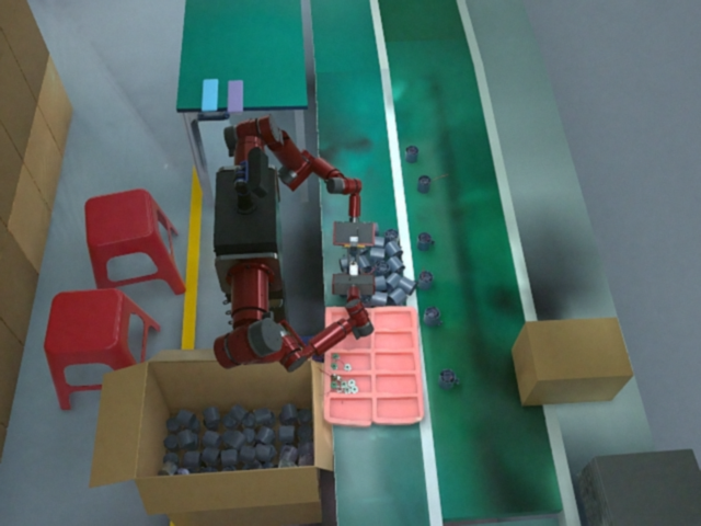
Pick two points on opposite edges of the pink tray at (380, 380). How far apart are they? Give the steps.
Real size ≈ 32.9 cm
Edge pixels: (324, 369), (420, 364)
Size in the image = √((420 − 324)² + (369 − 364)²) = 96 px
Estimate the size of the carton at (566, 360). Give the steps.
Real size ≈ 36.5 cm
Edge pixels: (513, 364), (628, 357)
Size in the image = √((628 − 513)² + (364 − 357)²) = 115 px
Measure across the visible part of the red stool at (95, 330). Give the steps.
Real size ≈ 42.0 cm
Edge pixels: (47, 362), (136, 304)
Size in the image = √((136 − 47)² + (362 − 304)²) = 106 px
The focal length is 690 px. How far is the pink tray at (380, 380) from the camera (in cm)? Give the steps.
Distance from the camera = focal length × real size ÷ size in the image = 690 × 32.9 ÷ 96 = 236.5 cm
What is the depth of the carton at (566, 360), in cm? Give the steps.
Distance from the camera = focal length × real size ÷ size in the image = 690 × 36.5 ÷ 115 = 219.0 cm
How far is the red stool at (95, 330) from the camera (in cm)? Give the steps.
Distance from the camera = focal length × real size ÷ size in the image = 690 × 42.0 ÷ 106 = 273.4 cm
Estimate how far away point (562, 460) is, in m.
2.22
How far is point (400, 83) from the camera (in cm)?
321.2
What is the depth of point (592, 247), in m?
2.70
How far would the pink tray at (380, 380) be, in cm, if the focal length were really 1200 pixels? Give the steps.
Distance from the camera = focal length × real size ÷ size in the image = 1200 × 32.9 ÷ 96 = 411.2 cm
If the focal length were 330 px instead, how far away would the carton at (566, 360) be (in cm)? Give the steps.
Distance from the camera = focal length × real size ÷ size in the image = 330 × 36.5 ÷ 115 = 104.7 cm
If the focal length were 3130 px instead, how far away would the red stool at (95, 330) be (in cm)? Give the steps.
Distance from the camera = focal length × real size ÷ size in the image = 3130 × 42.0 ÷ 106 = 1240.2 cm
